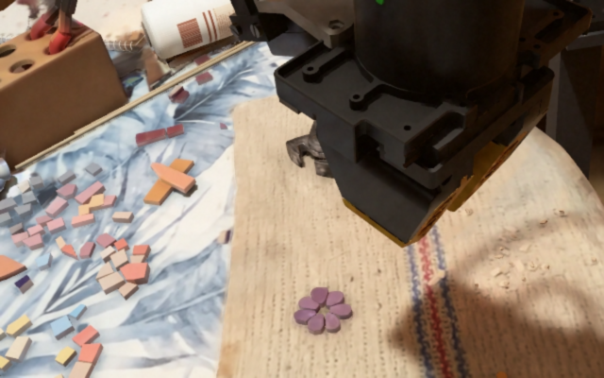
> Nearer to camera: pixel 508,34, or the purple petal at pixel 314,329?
pixel 508,34
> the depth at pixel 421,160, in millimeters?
244
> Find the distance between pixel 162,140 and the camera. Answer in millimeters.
666
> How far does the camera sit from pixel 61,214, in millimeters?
613
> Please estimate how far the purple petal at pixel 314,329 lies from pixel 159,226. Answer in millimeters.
180
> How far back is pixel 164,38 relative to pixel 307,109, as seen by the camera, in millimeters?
482
